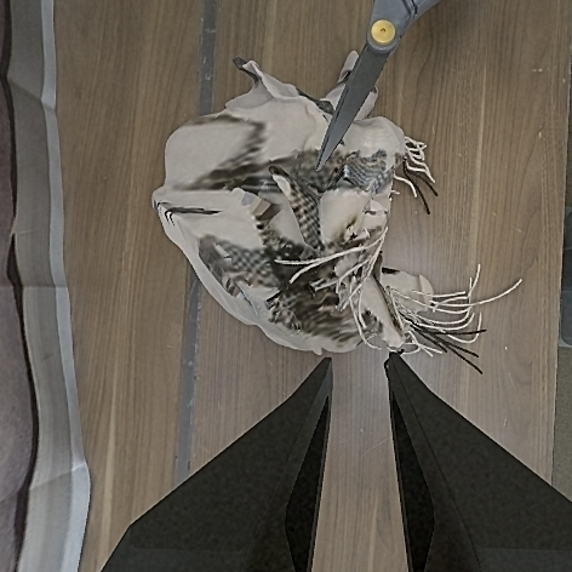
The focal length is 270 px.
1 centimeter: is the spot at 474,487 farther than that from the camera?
Yes.
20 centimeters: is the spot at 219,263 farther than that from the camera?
Yes.
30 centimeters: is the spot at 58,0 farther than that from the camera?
Yes.
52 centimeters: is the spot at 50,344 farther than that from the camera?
No.
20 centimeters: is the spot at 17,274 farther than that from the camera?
Yes.
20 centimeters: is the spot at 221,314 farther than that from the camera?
Yes.
